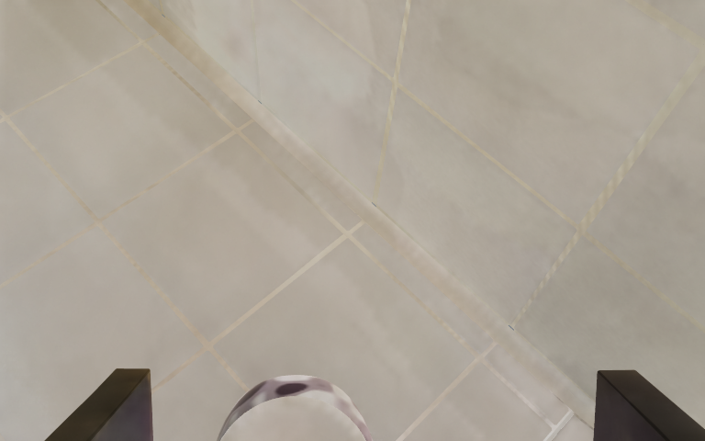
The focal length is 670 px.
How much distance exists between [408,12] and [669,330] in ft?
0.590

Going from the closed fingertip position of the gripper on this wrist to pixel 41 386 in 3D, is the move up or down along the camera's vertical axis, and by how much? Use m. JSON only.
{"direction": "down", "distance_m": 0.054}

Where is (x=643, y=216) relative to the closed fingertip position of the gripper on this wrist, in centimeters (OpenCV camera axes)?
(11.1, -3.9, 12.1)

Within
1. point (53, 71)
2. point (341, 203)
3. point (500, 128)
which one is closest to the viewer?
point (500, 128)

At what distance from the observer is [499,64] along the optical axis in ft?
0.889

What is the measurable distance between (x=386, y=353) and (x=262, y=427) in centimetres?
26.9

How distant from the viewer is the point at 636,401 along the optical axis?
112 millimetres

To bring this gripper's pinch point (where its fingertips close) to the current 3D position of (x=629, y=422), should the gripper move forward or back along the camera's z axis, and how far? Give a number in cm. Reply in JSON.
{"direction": "back", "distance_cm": 2.9}

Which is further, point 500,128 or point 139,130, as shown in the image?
point 139,130

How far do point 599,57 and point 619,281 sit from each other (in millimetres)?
110

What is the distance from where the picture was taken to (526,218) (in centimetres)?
31.8

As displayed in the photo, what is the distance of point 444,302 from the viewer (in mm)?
408

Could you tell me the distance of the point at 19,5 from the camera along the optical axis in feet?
1.686

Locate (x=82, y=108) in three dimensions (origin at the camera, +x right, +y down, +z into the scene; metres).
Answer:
(-0.189, -0.078, 0.466)

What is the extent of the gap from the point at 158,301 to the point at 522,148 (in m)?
0.231

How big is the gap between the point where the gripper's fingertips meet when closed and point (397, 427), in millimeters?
240

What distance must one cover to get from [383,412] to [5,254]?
246mm

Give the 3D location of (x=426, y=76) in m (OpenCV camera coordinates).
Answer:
(0.035, -0.067, 0.311)

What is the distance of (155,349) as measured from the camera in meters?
0.381

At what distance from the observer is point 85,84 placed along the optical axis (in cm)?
47.8

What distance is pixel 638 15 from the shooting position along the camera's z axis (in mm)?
212

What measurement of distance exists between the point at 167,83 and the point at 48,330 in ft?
0.641

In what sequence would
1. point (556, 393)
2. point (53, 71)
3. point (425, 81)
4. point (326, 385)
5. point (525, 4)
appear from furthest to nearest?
1. point (53, 71)
2. point (556, 393)
3. point (425, 81)
4. point (525, 4)
5. point (326, 385)

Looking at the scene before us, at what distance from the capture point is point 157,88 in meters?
0.480

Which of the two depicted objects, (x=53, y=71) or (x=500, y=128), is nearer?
(x=500, y=128)

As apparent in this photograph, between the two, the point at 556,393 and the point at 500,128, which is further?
the point at 556,393

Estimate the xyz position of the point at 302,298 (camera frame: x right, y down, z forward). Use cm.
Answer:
(-3.0, 4.7, 40.3)
